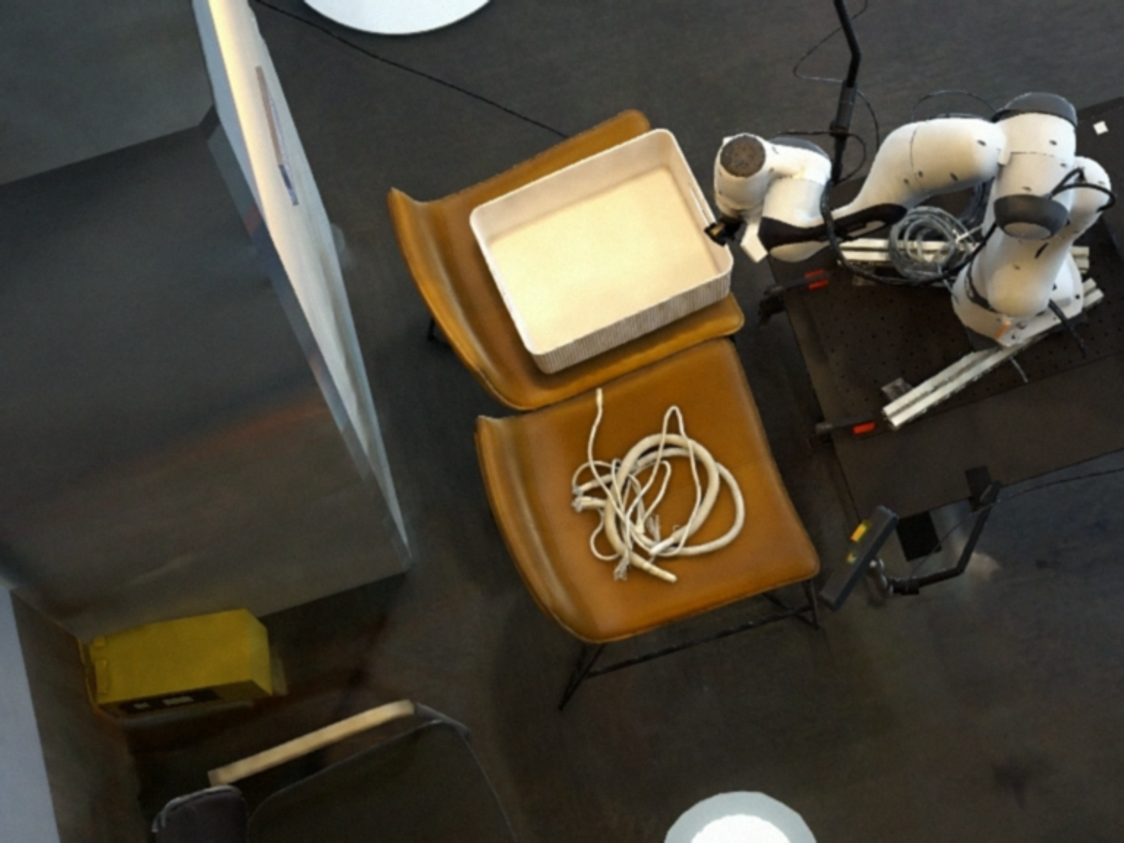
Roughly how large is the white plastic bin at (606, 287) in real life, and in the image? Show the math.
Actual size ≈ 40.0 cm
Edges: (502, 296), (707, 204)
Apparent size = √((707 - 502)² + (296 - 204)²) = 225 px
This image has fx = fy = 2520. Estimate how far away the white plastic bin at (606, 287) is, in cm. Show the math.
Depth = focal length × actual size / apparent size = 2520 × 40.0 / 225 = 448.0 cm
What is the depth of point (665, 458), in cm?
437.1
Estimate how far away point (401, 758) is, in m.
4.494
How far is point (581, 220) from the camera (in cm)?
445.5
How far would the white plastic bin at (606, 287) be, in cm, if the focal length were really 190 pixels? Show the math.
Depth = focal length × actual size / apparent size = 190 × 40.0 / 225 = 33.8 cm
